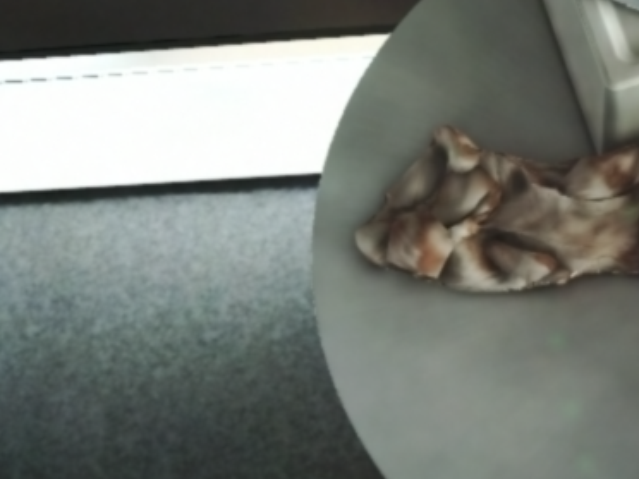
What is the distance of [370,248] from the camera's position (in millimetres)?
2229

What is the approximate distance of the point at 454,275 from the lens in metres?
2.224

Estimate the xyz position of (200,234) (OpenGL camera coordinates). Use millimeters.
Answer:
(-192, 8, -3166)

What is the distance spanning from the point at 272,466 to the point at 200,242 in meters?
0.407

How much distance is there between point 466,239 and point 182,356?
95.5 centimetres

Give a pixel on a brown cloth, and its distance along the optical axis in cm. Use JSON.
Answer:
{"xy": [581, 212], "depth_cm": 219.4}

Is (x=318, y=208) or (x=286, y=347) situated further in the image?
(x=286, y=347)

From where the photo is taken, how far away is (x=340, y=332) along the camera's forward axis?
222.4 centimetres

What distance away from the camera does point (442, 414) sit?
216.1cm

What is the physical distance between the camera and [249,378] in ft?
9.961

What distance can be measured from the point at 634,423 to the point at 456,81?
0.483 meters

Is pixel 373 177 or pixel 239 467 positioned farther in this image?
pixel 239 467

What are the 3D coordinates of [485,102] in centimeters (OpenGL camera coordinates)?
(19.7, 16.3, -233.1)

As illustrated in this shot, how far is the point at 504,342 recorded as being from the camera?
86.19 inches

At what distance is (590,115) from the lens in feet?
7.434

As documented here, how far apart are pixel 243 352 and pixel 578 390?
99.3cm

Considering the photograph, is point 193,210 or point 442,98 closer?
point 442,98

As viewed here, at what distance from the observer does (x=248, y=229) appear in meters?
3.156
